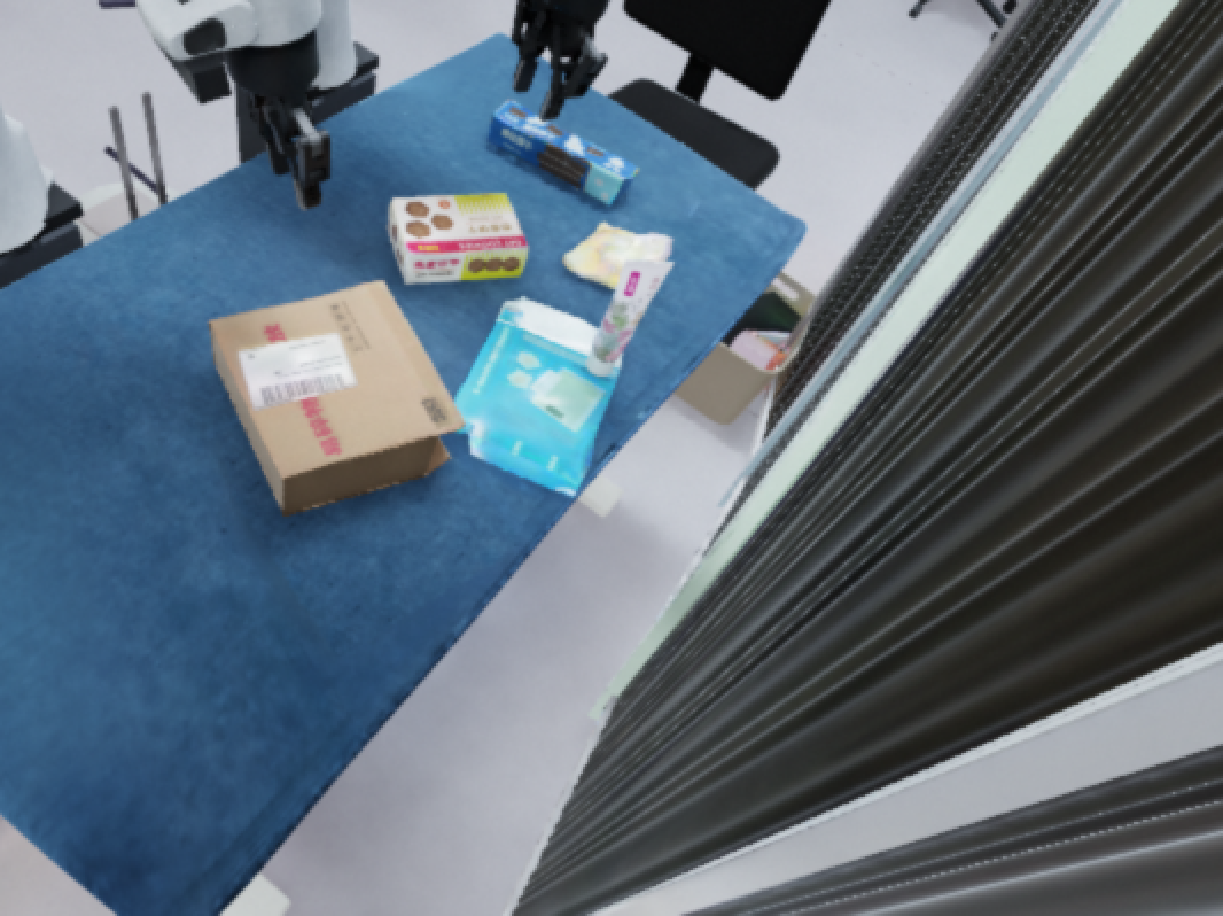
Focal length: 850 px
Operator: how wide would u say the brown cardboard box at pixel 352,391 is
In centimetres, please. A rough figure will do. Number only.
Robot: 19
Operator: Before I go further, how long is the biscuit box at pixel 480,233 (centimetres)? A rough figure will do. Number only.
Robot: 16
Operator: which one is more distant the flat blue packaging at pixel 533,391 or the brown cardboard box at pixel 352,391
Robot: flat blue packaging
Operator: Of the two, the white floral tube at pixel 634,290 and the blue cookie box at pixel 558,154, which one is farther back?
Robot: blue cookie box
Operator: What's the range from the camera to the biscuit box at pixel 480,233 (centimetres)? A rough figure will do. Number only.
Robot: 103
